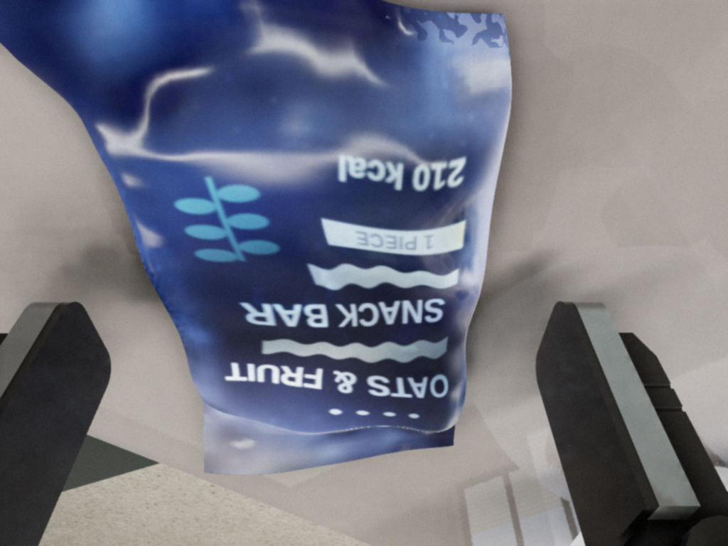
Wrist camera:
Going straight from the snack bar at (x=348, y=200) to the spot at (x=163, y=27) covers 3.3 centimetres.
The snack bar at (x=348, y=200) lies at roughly 7.8 centimetres from the camera.
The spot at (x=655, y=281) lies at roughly 11.2 centimetres from the camera.
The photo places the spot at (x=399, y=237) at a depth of 8.3 centimetres.
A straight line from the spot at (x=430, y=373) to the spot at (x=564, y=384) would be 3.0 centimetres long.
